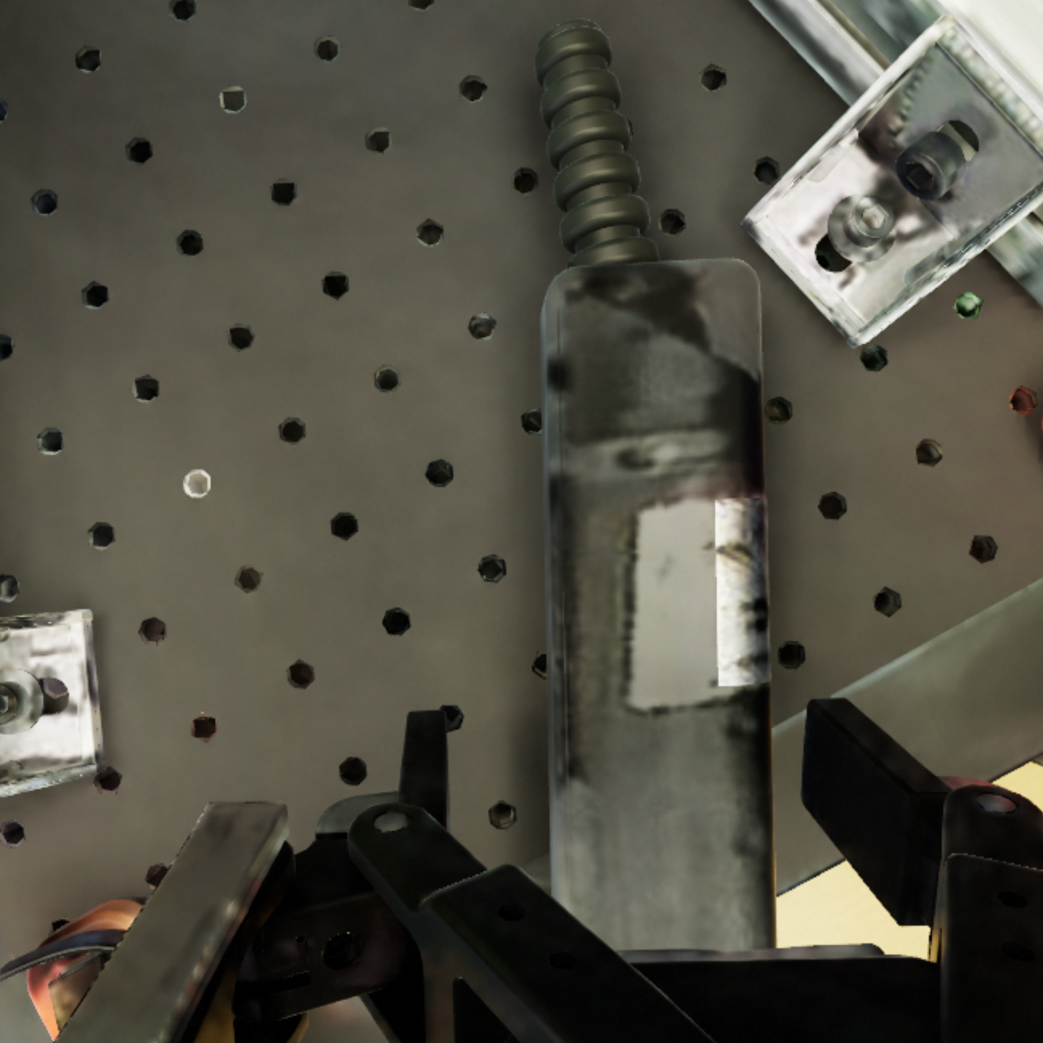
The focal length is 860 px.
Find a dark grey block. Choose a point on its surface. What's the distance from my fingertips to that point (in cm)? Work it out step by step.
Where the fingertips would meet: at (620, 740), depth ≈ 17.0 cm
Dark grey block: at (650, 617), depth ≈ 17.1 cm
Forward = object depth − fingertip depth = 17.1 − 17.0 = 0.1 cm
Right of the fingertips ≈ 0.6 cm
Down from the fingertips ≈ -2.4 cm
Distance = √(forward² + right² + down²) = √(0.1² + 0.6² + (-2.4)²) = 2.5 cm
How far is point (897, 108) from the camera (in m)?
0.18
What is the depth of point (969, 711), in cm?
21.1
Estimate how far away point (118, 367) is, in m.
0.20
